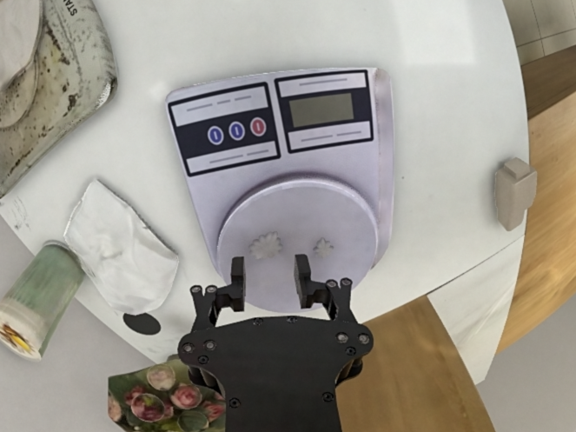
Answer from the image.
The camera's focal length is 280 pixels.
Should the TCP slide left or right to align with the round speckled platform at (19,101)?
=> left
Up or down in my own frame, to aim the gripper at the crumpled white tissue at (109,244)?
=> down
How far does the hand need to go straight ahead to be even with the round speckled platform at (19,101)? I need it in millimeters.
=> 58
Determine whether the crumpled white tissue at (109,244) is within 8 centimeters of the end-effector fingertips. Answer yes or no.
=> No
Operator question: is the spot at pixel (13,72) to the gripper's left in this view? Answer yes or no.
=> Yes
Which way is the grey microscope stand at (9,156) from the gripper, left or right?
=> left
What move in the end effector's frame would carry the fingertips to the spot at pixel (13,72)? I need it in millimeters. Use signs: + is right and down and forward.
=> -207, -150, 53
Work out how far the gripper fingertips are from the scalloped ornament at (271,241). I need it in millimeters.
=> 40
